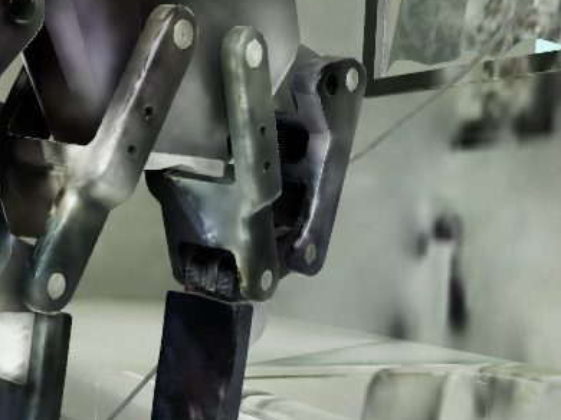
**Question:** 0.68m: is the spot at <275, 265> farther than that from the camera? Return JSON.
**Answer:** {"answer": false}

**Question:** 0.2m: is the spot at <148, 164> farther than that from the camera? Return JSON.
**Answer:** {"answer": true}

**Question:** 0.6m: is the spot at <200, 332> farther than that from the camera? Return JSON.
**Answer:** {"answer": false}

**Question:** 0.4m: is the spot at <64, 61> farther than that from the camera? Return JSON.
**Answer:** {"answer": false}

